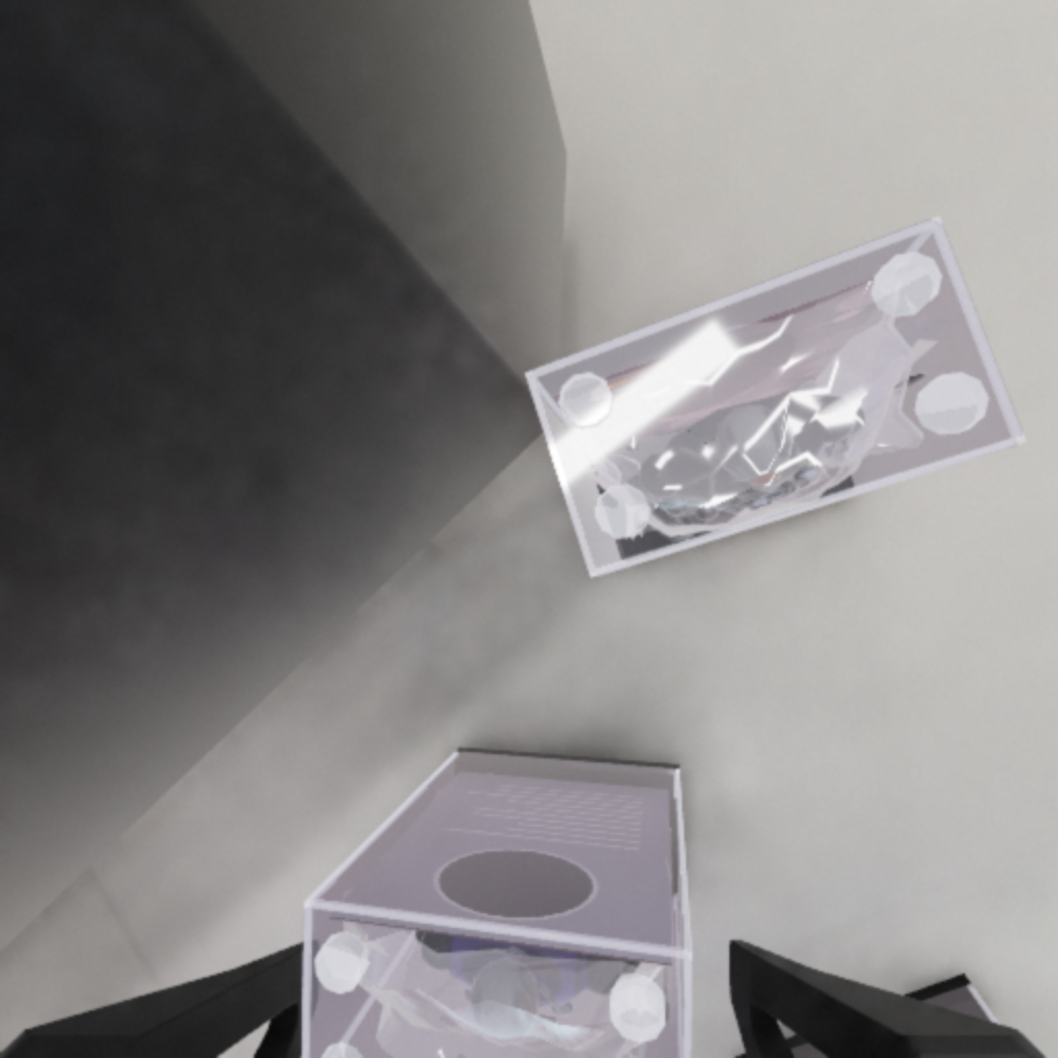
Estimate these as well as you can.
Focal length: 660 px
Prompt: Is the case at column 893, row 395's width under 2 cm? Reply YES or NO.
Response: NO

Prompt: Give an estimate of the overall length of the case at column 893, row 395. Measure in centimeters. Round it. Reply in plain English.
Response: Physically, the case at column 893, row 395 is about 8 cm in length.

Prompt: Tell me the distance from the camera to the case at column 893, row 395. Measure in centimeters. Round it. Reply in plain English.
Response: The case at column 893, row 395 lies at roughly 13 cm from the camera.

